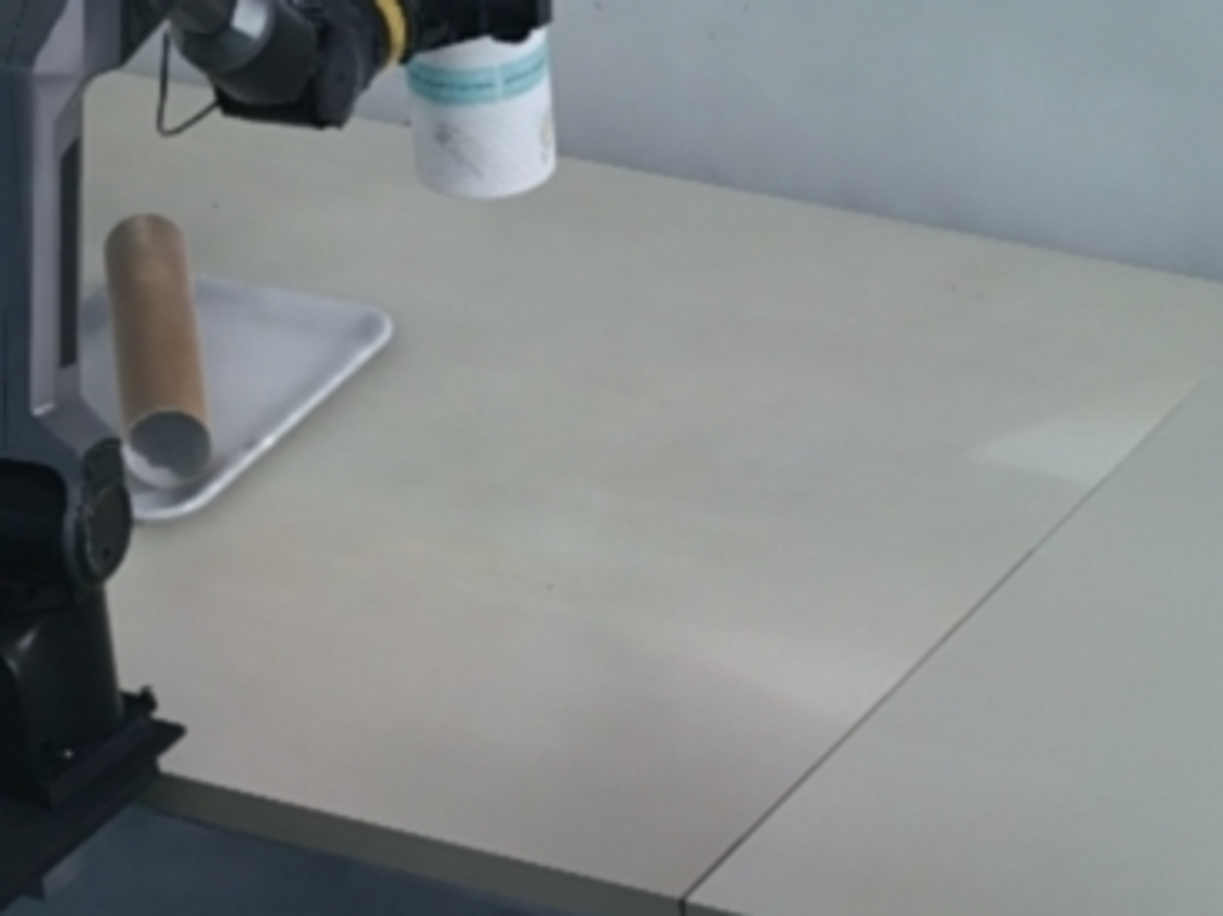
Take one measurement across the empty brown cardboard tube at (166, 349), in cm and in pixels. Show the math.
Actual size ≈ 4.9 cm
Opposite edges: (113, 356), (200, 345)
Size in the image = sqrt((200 - 113)^2 + (356 - 345)^2) = 88 px
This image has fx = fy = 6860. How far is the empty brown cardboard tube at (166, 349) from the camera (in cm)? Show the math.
Depth = focal length * actual size / size in the image = 6860 * 4.9 / 88 = 382.0 cm
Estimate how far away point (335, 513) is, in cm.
380.4
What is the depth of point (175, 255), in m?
3.98
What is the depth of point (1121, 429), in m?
3.80
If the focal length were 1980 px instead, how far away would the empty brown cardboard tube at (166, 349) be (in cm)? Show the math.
Depth = focal length * actual size / size in the image = 1980 * 4.9 / 88 = 110.2 cm
